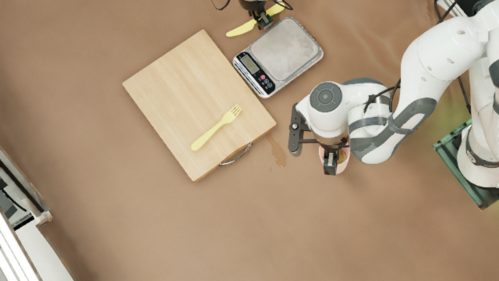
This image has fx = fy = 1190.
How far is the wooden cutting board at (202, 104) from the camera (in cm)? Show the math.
True size ~ 25.8 cm
Edge pixels: (159, 136), (240, 77)
Size in pixels = sqrt((240 - 159)**2 + (136 - 77)**2) = 100 px
Depth = focal length * true size / size in pixels = 1190 * 25.8 / 100 = 307.0 cm
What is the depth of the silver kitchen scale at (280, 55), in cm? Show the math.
True size ~ 20.0 cm
Edge pixels: (247, 81), (308, 33)
Size in pixels = sqrt((308 - 247)**2 + (81 - 33)**2) = 78 px
Depth = focal length * true size / size in pixels = 1190 * 20.0 / 78 = 305.1 cm
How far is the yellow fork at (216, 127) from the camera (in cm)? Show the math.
True size ~ 16.3 cm
Edge pixels: (192, 149), (240, 107)
Size in pixels = sqrt((240 - 192)**2 + (149 - 107)**2) = 64 px
Depth = focal length * true size / size in pixels = 1190 * 16.3 / 64 = 303.1 cm
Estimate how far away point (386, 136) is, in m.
2.45
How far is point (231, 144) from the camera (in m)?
2.97
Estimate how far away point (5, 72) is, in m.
3.12
